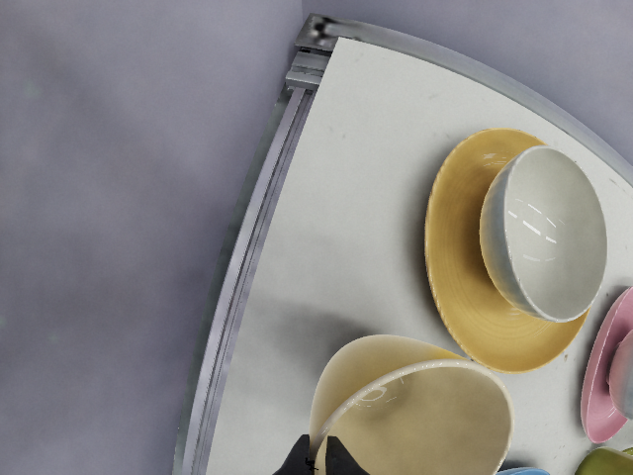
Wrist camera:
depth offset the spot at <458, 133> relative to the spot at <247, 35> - 5.1 centimeters
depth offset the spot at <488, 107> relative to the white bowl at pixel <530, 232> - 3.2 centimeters
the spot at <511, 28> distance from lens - 16.8 centimeters
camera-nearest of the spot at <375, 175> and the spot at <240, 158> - the spot at <375, 175>
